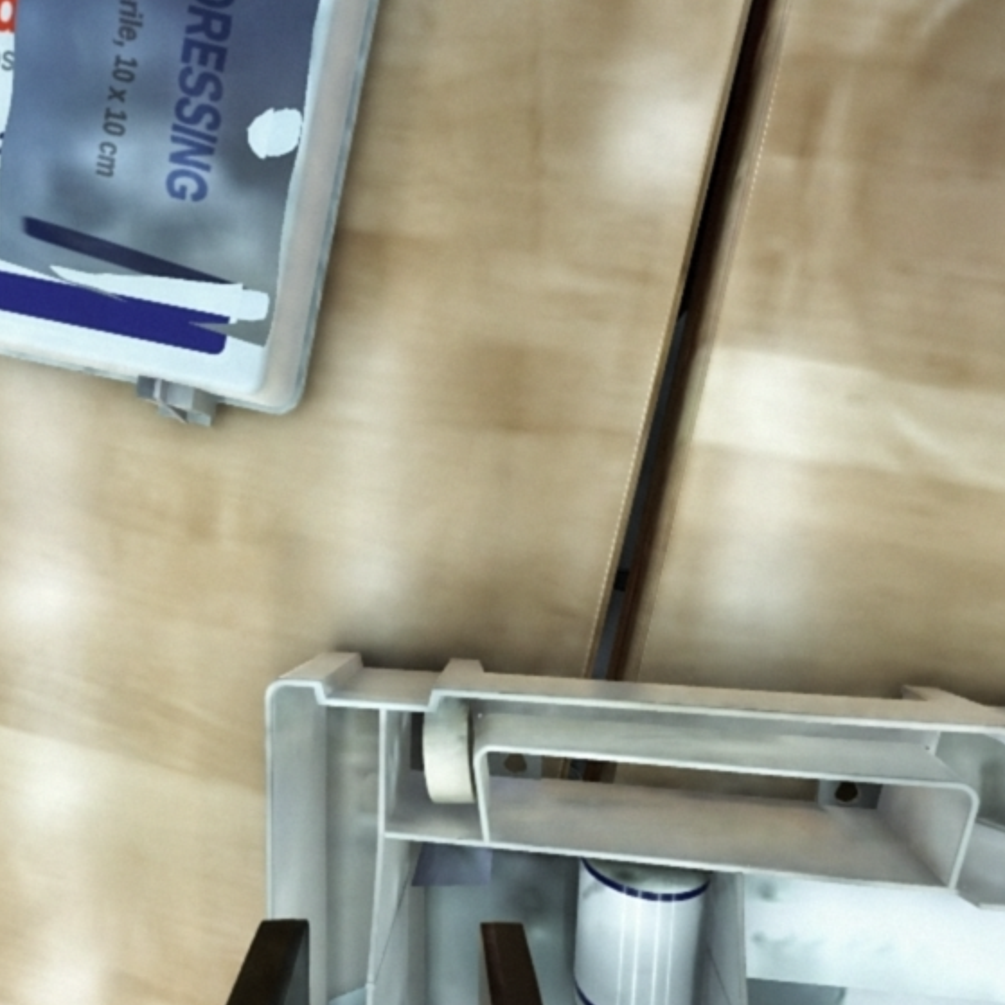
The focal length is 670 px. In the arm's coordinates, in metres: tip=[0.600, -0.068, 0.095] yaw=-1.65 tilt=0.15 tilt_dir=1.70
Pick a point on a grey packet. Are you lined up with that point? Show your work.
Grey packet: at (178, 74)
Where the gripper would land: (450, 773)
Gap right in the image ~ -0.070 m
Gap up in the image ~ 0.180 m
Image right, in the arm's axes = (cos(yaw), sin(yaw)) = (cos(-1.65), sin(-1.65)) = (-0.079, -0.997)
Image up, in the arm's axes = (-sin(yaw), cos(yaw)) = (0.997, -0.079)
Move = gap right * image right + gap up * image up = -0.070 * (-0.079, -0.997) + 0.180 * (0.997, -0.079) = (0.185, 0.056) m
Target = tip + move = (0.600, -0.068) + (0.185, 0.056) = (0.785, -0.012) m
Distance to move = sqrt(0.185**2 + 0.056**2) = 0.193 m
Lined up (within 0.02 m)? 0.193 >= 0.02, so no
